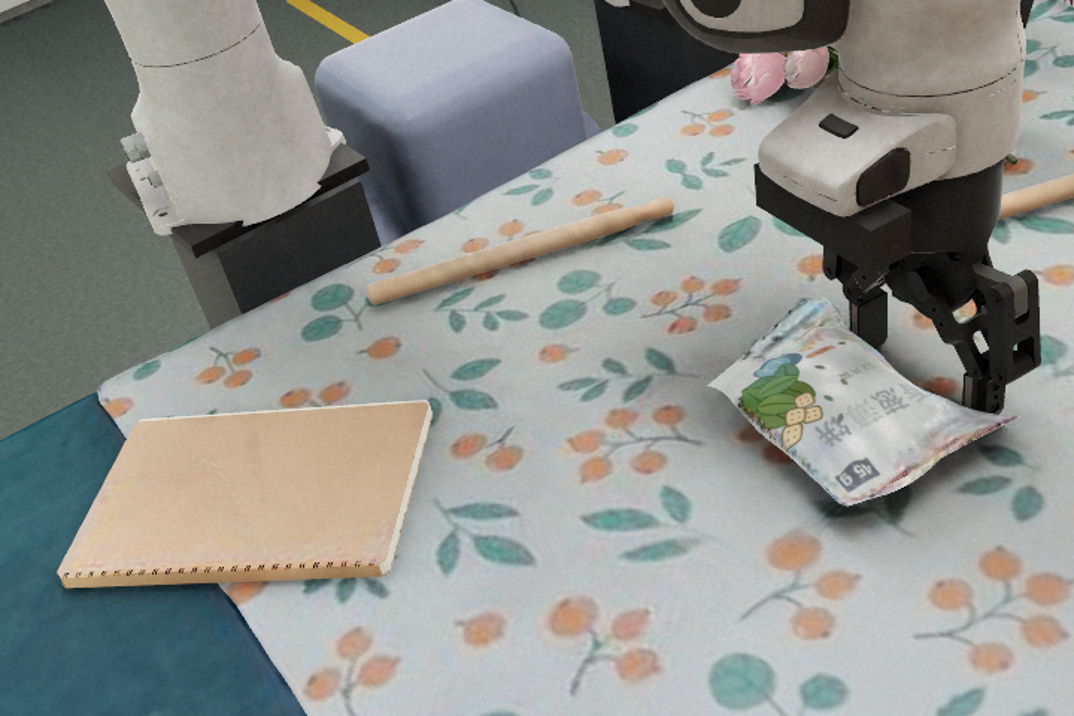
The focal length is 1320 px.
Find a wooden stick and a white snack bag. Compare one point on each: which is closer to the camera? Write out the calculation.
Wooden stick: at (621, 220), depth ≈ 97.1 cm
White snack bag: at (842, 430), depth ≈ 72.3 cm
Comparison: 72.3 < 97.1
Closer: white snack bag
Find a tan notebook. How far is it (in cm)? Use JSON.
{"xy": [322, 512], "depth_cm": 79.0}
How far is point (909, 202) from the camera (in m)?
0.666
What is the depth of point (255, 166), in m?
1.080
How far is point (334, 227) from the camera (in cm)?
113.8
